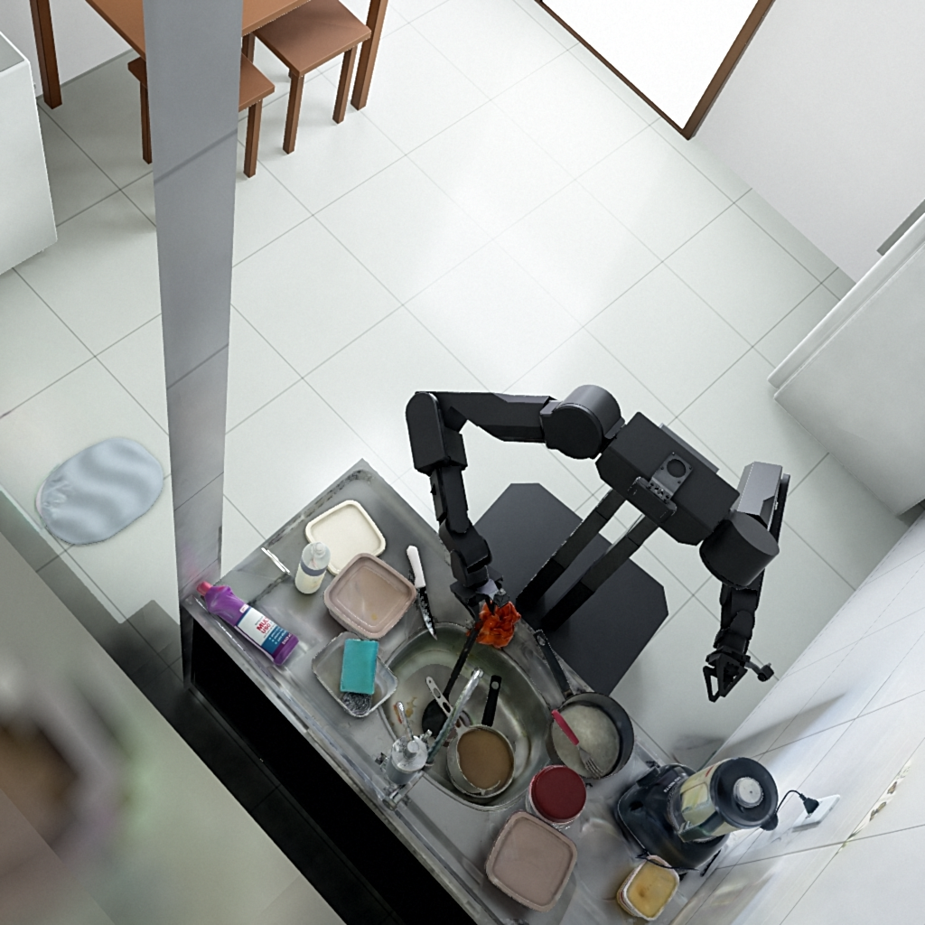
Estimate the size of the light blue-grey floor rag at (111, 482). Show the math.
Real size ≈ 36.7 cm
Opposite edges: (47, 526), (152, 456)
Size in pixels = √((152 − 47)² + (526 − 456)²) = 126 px
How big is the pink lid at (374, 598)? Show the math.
Real size ≈ 16.5 cm
Opposite edges: (340, 571), (399, 619)
Size in pixels = √((399 − 340)² + (619 − 571)²) = 76 px
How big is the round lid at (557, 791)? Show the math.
Real size ≈ 12.0 cm
Opposite edges: (557, 765), (557, 824)
Size in pixels = 824 − 765 = 59 px
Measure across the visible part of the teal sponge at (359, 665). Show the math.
Real size ≈ 11.0 cm
Opposite edges: (356, 692), (362, 640)
Size in pixels = √((362 − 356)² + (692 − 640)²) = 52 px
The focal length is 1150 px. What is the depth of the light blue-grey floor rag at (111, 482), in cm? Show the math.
Distance = focal length × real size ÷ size in pixels = 1150 × 36.7 ÷ 126 = 335.0 cm
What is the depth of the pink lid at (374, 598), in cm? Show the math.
Distance = focal length × real size ÷ size in pixels = 1150 × 16.5 ÷ 76 = 249.7 cm
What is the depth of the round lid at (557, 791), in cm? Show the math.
Distance = focal length × real size ÷ size in pixels = 1150 × 12.0 ÷ 59 = 233.9 cm
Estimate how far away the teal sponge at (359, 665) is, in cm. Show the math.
Distance = focal length × real size ÷ size in pixels = 1150 × 11.0 ÷ 52 = 243.3 cm
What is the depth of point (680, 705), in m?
3.534
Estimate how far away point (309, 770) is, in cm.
270.3
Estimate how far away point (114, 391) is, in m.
3.548
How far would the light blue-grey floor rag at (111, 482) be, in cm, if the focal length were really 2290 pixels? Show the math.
Distance = focal length × real size ÷ size in pixels = 2290 × 36.7 ÷ 126 = 667.0 cm
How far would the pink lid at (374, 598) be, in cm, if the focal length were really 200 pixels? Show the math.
Distance = focal length × real size ÷ size in pixels = 200 × 16.5 ÷ 76 = 43.4 cm
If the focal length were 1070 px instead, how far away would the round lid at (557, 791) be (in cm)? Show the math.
Distance = focal length × real size ÷ size in pixels = 1070 × 12.0 ÷ 59 = 217.6 cm
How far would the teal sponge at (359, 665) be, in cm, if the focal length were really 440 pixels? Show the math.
Distance = focal length × real size ÷ size in pixels = 440 × 11.0 ÷ 52 = 93.1 cm
